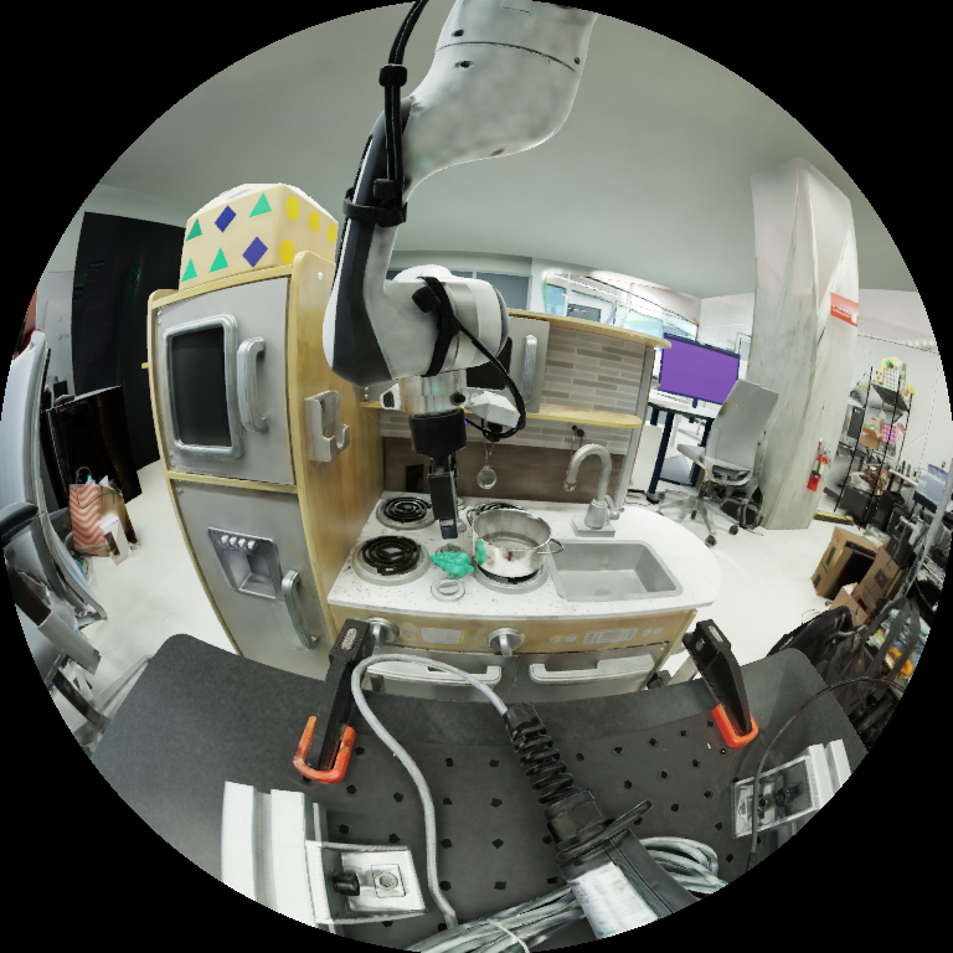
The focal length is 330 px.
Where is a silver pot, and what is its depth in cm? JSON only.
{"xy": [505, 535], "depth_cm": 59.6}
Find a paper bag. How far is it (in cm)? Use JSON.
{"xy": [111, 501], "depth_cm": 94.6}
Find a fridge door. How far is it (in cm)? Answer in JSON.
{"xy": [264, 608], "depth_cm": 45.5}
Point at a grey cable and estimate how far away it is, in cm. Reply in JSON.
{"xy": [381, 658], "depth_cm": 17.4}
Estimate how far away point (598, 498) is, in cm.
64.8
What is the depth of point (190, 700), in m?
0.129
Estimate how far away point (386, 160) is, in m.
0.136
